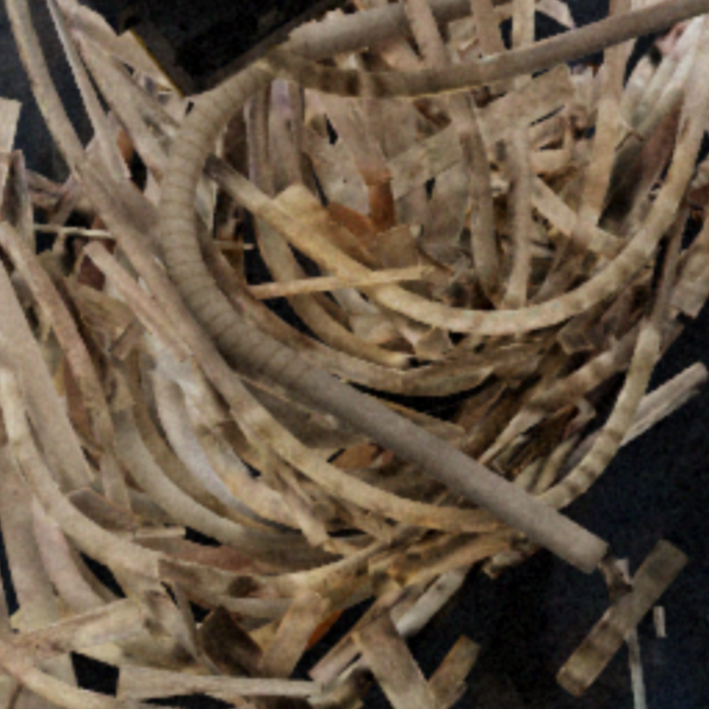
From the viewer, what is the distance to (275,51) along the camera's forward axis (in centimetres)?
109.9

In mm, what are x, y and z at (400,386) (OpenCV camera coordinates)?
(14, 10, 1158)

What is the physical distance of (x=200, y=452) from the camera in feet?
3.902

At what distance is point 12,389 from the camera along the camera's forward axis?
1.173 m

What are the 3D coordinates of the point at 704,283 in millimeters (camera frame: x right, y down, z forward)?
(107, -22, 1178)

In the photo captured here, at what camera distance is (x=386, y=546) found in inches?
46.59

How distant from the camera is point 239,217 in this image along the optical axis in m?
1.207

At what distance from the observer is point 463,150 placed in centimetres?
116.5

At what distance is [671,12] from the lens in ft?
3.617

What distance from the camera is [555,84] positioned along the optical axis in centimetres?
114.8
